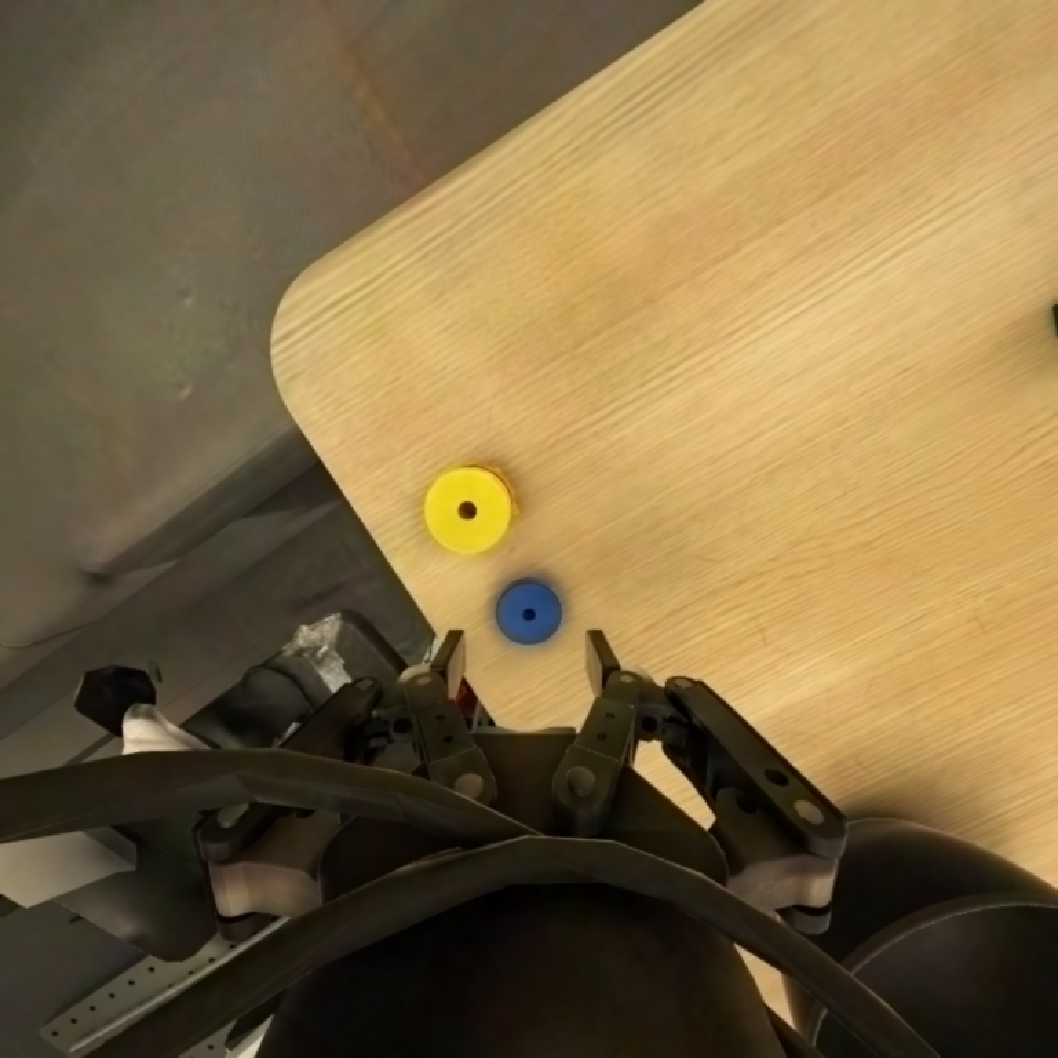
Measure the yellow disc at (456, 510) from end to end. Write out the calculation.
Physical size ≈ 3.6 cm
Edge pixels: (424, 510), (511, 510)
Apparent size = 511 − 424 = 87 px
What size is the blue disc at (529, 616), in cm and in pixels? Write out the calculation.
Physical size ≈ 3.8 cm
Edge pixels: (529, 577), (529, 644)
Apparent size = 644 − 577 = 67 px
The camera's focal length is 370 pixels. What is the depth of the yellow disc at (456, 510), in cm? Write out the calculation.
Depth = focal length × physical size / apparent size = 370 × 3.6 / 87 = 15.3 cm
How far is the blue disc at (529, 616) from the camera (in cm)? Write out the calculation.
Depth = focal length × physical size / apparent size = 370 × 3.8 / 67 = 21.0 cm
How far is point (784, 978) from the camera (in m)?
0.213
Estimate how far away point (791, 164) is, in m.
0.178
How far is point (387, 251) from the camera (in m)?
0.184
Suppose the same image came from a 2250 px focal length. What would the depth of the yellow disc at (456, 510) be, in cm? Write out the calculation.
Depth = focal length × physical size / apparent size = 2250 × 3.6 / 87 = 93.1 cm
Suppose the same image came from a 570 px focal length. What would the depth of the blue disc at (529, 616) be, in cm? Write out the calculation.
Depth = focal length × physical size / apparent size = 570 × 3.8 / 67 = 32.3 cm
